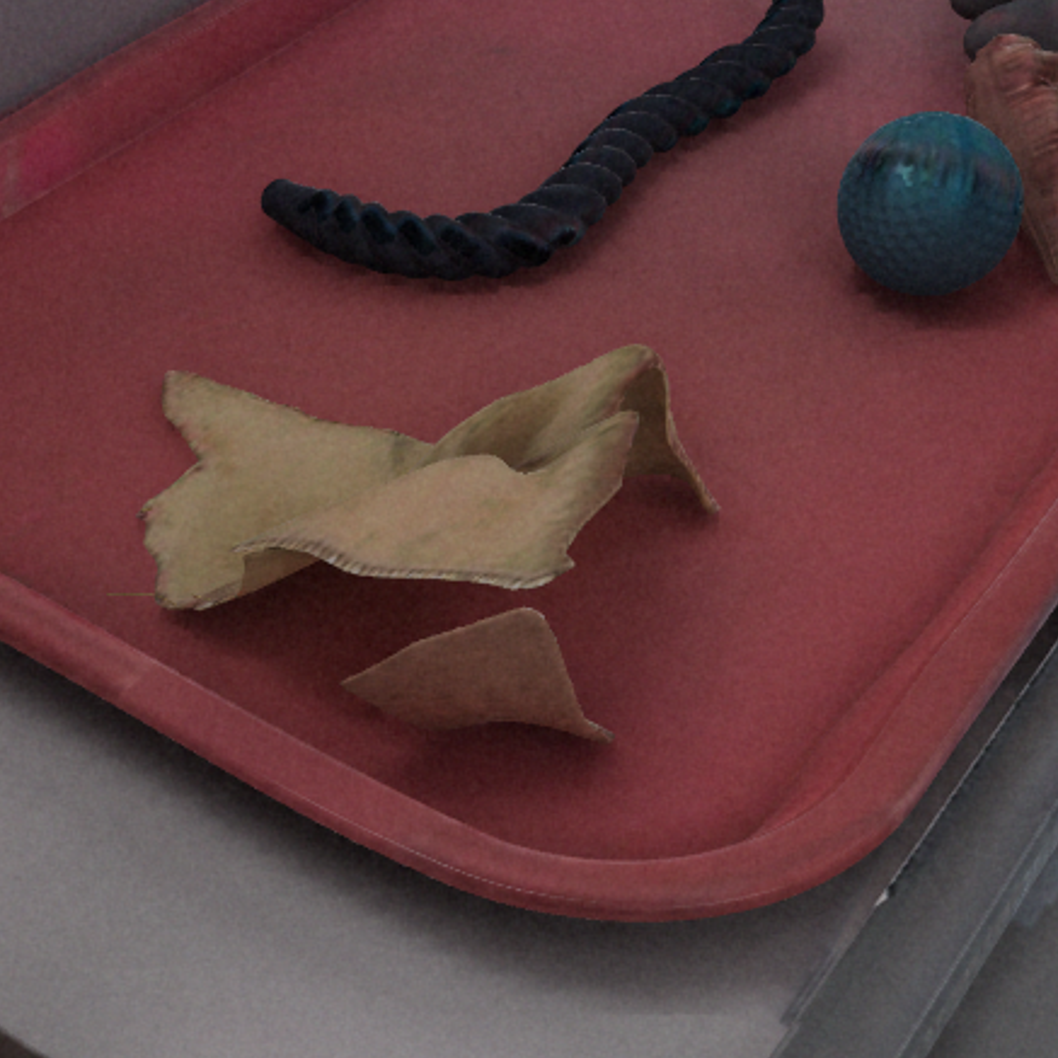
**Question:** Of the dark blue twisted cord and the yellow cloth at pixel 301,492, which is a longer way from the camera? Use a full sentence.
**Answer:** From the camera's viewpoint, the farther of the dark blue twisted cord and the yellow cloth at pixel 301,492 is the dark blue twisted cord.

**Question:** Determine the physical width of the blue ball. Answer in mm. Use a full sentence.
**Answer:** The true width of the blue ball is 40 millimetres.

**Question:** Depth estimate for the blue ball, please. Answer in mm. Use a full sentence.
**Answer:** In camera coordinates, the blue ball has a depth of 401 millimetres.

